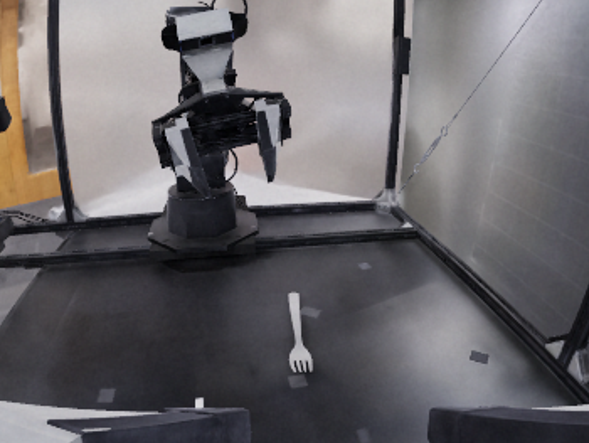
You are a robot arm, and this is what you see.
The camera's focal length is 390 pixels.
Estimate depth: point column 125, row 288.
Answer:
0.577 metres
What depth would a depth sensor at the camera report for the white fork @ column 298, row 356?
Answer:
0.437 metres
How far into the scene is point column 275, row 292, counting from the camera?
Answer:
0.575 metres
Please report how much more distance separates the camera from point column 160, row 329 than from point column 180, row 376.
Answer:
0.080 metres
